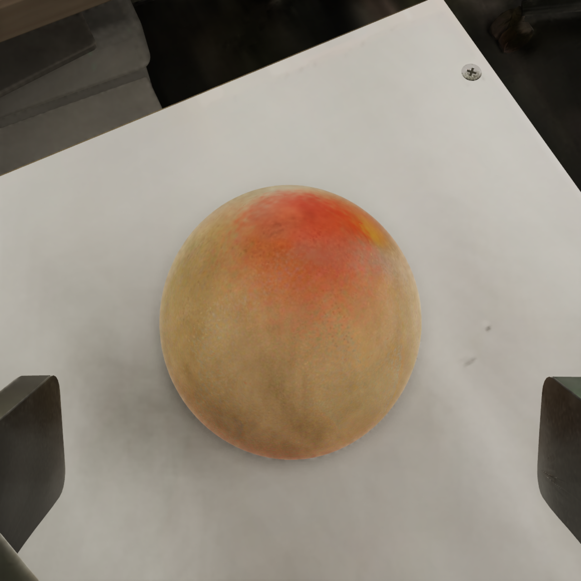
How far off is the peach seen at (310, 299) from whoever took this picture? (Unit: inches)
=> About 6.2 inches from the camera.
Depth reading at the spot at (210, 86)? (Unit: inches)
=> 47.6 inches.
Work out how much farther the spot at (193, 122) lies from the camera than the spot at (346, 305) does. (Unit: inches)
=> Depth difference is 4.0 inches.
